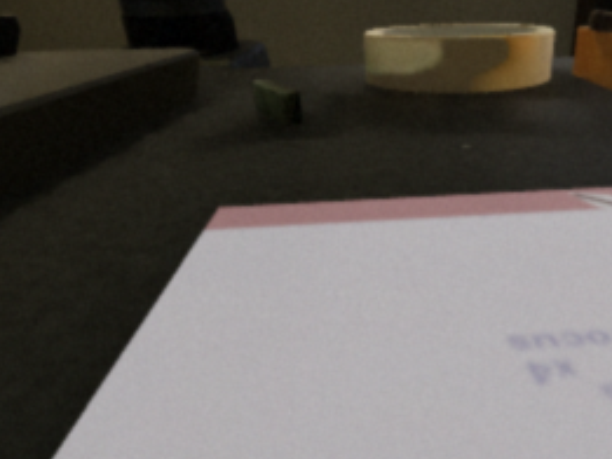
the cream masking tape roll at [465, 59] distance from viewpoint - 23.0 cm.
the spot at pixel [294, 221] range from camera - 10.6 cm.
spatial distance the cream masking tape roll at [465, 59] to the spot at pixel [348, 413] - 20.8 cm.
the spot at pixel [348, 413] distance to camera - 5.4 cm.
